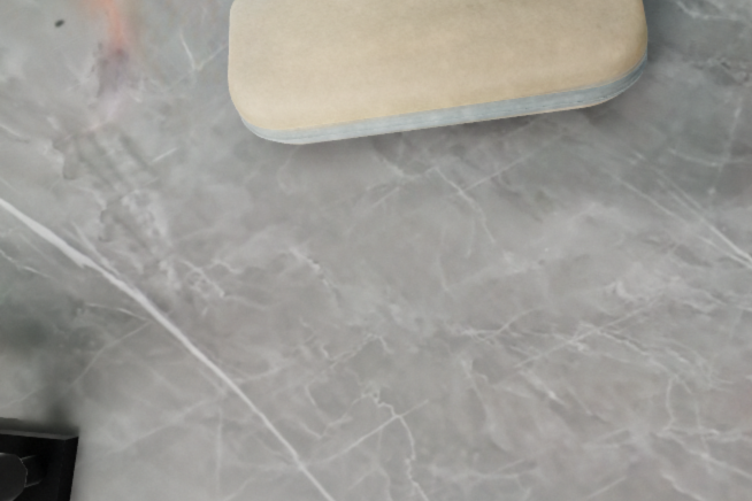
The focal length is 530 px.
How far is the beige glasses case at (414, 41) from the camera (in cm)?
20.8
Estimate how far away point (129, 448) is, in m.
0.248
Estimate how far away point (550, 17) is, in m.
0.199
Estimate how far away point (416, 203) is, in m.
0.245
